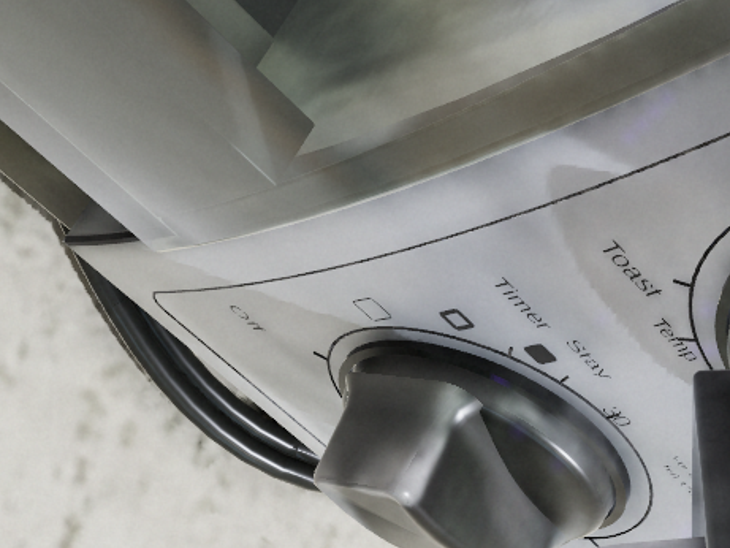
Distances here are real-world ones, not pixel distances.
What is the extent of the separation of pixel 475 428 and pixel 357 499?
0.63 inches

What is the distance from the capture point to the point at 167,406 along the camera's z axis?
0.975 ft

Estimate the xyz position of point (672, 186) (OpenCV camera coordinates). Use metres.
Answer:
(0.029, -0.008, 0.184)

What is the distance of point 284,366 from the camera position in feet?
0.82

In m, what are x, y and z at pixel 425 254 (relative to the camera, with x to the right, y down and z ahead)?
(0.006, -0.002, 0.208)

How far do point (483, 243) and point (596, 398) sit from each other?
26 mm

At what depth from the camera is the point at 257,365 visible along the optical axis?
0.26 metres

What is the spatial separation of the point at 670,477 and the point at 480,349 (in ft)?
0.09

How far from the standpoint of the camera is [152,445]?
0.968ft

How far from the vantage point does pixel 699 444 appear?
0.15 meters

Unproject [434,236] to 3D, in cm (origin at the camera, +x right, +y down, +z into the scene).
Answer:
(0.7, -0.4, 20.4)

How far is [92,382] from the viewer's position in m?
0.29

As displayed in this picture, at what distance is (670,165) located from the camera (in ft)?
0.60

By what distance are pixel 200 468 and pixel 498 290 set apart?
104mm

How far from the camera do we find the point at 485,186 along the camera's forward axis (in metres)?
0.19

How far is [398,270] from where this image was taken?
0.21 metres
